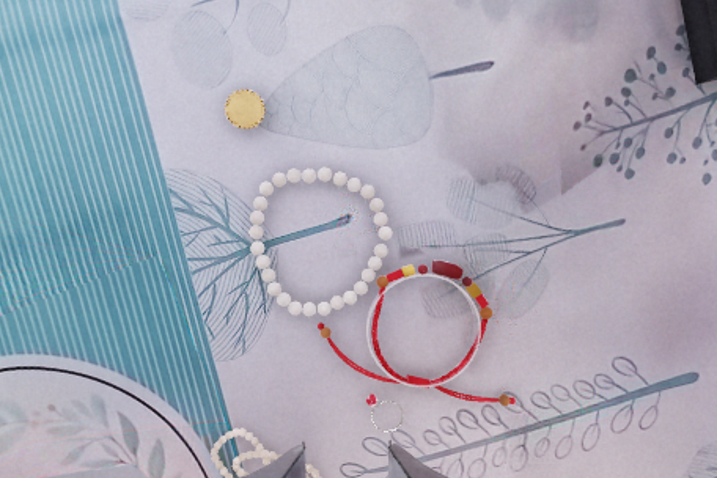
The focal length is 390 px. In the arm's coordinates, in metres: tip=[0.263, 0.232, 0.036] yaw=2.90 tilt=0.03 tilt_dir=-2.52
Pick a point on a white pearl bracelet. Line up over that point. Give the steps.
White pearl bracelet: at (362, 288)
Going straight down, the gripper lands at: (343, 406)
Offset right in the picture ~ 0.010 m
Offset up in the picture ~ 0.065 m
Picture right, in the arm's axes = (cos(yaw), sin(yaw)) = (cos(2.90), sin(2.90)) = (-0.971, 0.239)
Picture up, in the arm's axes = (-sin(yaw), cos(yaw)) = (-0.239, -0.971)
Move = offset right * picture right + offset up * picture up = 0.010 * (-0.971, 0.239) + 0.065 * (-0.239, -0.971) = (-0.025, -0.061) m
New position = tip + move = (0.263, 0.232) + (-0.025, -0.061) = (0.238, 0.171) m
Distance to move = sqrt((-0.025)**2 + (-0.061)**2) = 0.066 m
Lined up before the move (within 0.02 m)? 0.066 >= 0.02, so no
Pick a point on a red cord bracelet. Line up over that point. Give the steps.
Red cord bracelet: at (452, 271)
Going straight down, the gripper lands at: (343, 406)
Offset right in the picture ~ 0.054 m
Offset up in the picture ~ 0.075 m
Picture right, in the arm's axes = (cos(yaw), sin(yaw)) = (cos(2.90), sin(2.90)) = (-0.971, 0.239)
Picture up, in the arm's axes = (-sin(yaw), cos(yaw)) = (-0.239, -0.971)
Move = offset right * picture right + offset up * picture up = 0.054 * (-0.971, 0.239) + 0.075 * (-0.239, -0.971) = (-0.070, -0.060) m
New position = tip + move = (0.263, 0.232) + (-0.070, -0.060) = (0.193, 0.172) m
Distance to move = sqrt((-0.070)**2 + (-0.060)**2) = 0.092 m
Lined up before the move (within 0.02 m)? 0.092 >= 0.02, so no
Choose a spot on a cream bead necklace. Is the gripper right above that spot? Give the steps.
Cream bead necklace: at (242, 455)
Going straight down, the gripper lands at: (343, 406)
Offset right in the picture ~ -0.054 m
Offset up in the picture ~ -0.025 m
Picture right, in the arm's axes = (cos(yaw), sin(yaw)) = (cos(2.90), sin(2.90)) = (-0.971, 0.239)
Picture up, in the arm's axes = (-sin(yaw), cos(yaw)) = (-0.239, -0.971)
Move = offset right * picture right + offset up * picture up = -0.054 * (-0.971, 0.239) + (-0.025) * (-0.239, -0.971) = (0.058, 0.011) m
New position = tip + move = (0.263, 0.232) + (0.058, 0.011) = (0.321, 0.243) m
Distance to move = sqrt(0.058**2 + 0.011**2) = 0.059 m
Lined up (within 0.02 m)? 0.059 >= 0.02, so no
